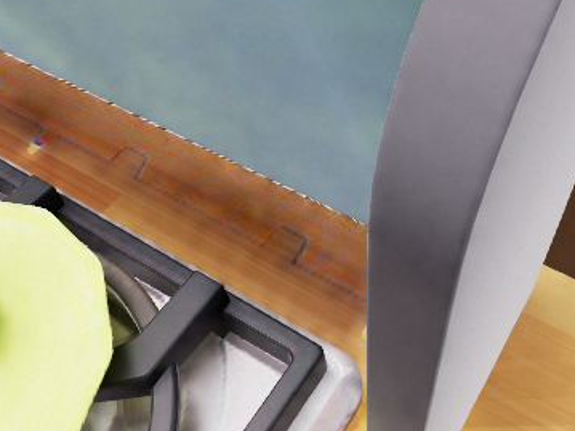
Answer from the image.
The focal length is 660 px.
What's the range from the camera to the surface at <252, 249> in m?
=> 0.217
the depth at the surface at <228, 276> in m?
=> 0.211
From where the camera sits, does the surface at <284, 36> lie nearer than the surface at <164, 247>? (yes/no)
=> yes
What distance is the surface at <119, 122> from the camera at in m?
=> 0.259
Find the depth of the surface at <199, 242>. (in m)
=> 0.220
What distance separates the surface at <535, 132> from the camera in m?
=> 0.066
